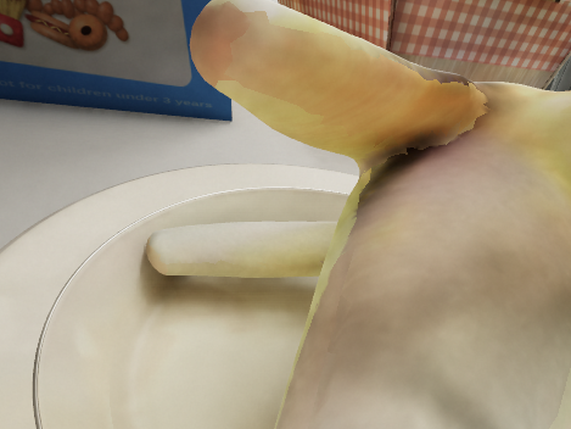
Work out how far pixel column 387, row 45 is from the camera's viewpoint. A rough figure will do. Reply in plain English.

It's roughly 10 inches from the lens.

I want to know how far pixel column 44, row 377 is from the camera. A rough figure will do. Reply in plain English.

Around 3 inches.

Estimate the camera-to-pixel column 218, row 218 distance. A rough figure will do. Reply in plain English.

Pixel column 218, row 218 sits about 5 inches away.

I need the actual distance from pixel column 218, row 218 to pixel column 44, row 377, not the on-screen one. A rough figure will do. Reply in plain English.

It comes to 3 inches.

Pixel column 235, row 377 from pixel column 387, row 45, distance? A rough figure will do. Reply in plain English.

roughly 9 inches

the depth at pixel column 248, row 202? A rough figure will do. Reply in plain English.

Close to 5 inches.

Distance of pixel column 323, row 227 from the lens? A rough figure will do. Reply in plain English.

Approximately 4 inches.

